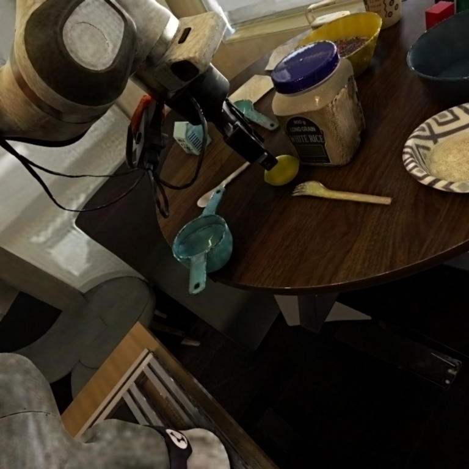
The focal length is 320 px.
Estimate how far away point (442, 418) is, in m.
1.09
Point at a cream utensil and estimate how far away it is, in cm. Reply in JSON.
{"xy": [314, 191], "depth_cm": 48.2}
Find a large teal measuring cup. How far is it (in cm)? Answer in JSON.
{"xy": [214, 258], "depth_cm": 45.5}
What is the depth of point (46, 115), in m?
0.32
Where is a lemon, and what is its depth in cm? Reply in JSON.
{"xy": [284, 167], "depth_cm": 51.0}
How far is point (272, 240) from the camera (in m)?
0.48
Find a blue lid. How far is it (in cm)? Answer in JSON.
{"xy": [303, 73], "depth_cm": 41.8}
